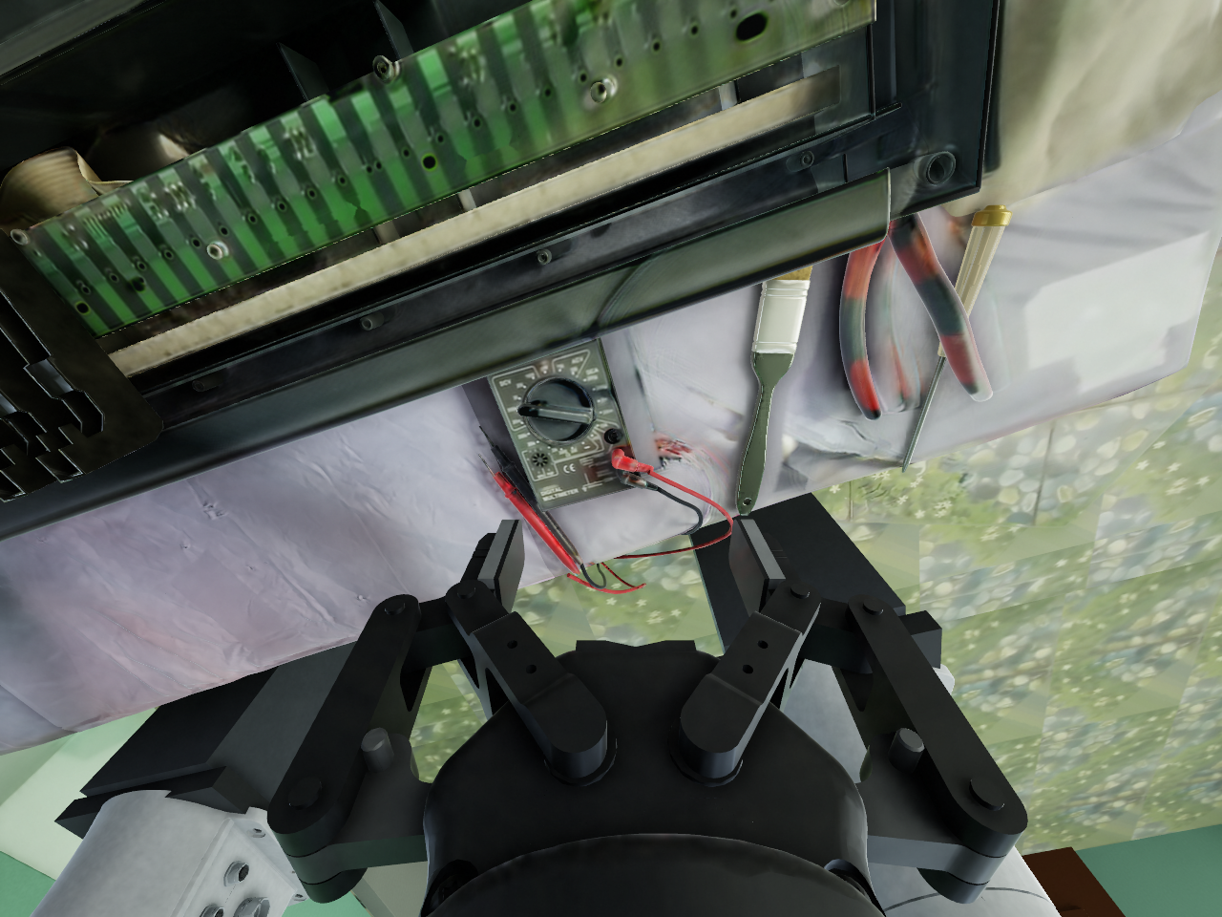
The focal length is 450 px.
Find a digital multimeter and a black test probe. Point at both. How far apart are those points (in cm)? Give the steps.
Digital multimeter: pixel (549, 429), depth ~ 25.0 cm
Black test probe: pixel (498, 454), depth ~ 26.9 cm
Gap across the image ~ 3.6 cm
Depth gap = 26.9 - 25.0 = 1.9 cm
Total distance = sqrt(gap across the image**2 + depth gap**2) = sqrt(3.6**2 + 1.9**2) = 4.1 cm
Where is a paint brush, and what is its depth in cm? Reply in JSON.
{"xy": [774, 306], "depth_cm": 23.2}
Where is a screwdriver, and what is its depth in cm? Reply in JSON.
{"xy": [994, 222], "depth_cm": 21.1}
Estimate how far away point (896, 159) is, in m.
0.189
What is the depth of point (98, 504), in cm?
24.1
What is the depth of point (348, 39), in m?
0.183
